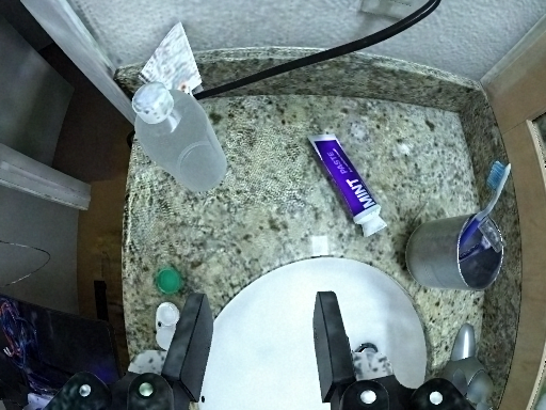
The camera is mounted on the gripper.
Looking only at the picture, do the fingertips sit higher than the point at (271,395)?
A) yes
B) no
A
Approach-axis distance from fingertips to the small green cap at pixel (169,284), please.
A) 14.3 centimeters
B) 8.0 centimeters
A
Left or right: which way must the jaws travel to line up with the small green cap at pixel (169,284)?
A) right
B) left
B
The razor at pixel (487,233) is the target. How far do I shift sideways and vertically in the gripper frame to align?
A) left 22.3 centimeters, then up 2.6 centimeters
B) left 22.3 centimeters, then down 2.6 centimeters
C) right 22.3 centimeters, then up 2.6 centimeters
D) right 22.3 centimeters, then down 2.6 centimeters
D
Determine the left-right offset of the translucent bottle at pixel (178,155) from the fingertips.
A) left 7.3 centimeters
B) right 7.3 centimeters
A
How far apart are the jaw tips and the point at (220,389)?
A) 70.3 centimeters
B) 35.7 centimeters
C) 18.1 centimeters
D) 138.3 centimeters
B
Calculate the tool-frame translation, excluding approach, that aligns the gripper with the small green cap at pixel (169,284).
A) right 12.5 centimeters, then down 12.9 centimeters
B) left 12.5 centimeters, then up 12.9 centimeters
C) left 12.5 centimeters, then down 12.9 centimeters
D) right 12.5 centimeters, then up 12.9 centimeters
C
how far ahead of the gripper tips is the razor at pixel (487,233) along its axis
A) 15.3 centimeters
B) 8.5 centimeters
B
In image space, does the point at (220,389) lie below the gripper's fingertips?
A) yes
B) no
A
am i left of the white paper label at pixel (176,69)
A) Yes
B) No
B
